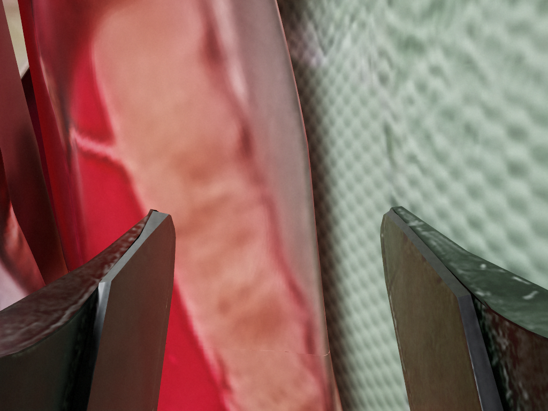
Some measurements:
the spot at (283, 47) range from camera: 171mm
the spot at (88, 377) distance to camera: 87mm
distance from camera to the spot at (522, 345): 73mm
